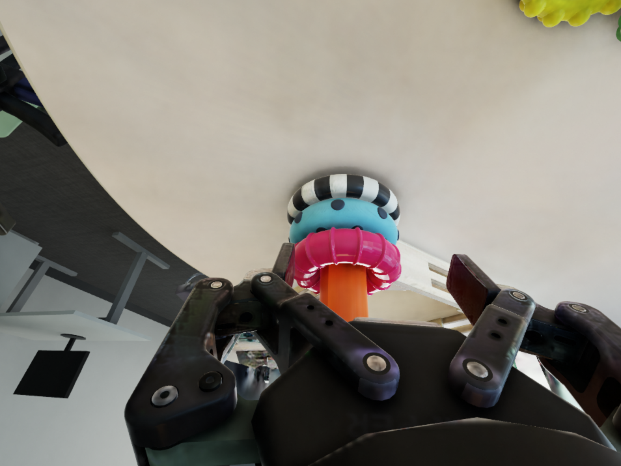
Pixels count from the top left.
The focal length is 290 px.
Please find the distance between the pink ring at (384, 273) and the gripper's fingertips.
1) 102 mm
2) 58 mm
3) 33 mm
2) 58 mm
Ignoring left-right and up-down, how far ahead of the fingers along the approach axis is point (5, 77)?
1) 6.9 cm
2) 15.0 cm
2) 15.0 cm
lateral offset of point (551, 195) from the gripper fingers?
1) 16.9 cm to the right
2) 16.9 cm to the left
1) 16.9 cm to the right
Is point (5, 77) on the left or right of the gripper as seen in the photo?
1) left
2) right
1) left
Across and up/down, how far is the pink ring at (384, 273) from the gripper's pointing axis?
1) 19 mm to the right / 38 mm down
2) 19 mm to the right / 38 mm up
1) 19 mm to the right / 38 mm down
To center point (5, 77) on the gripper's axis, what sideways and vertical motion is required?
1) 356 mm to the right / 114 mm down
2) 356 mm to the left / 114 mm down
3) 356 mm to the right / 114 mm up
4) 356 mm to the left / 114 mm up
4) 356 mm to the left / 114 mm up
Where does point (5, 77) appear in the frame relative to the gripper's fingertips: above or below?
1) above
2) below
1) above
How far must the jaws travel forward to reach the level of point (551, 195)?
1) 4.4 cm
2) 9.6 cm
2) 9.6 cm
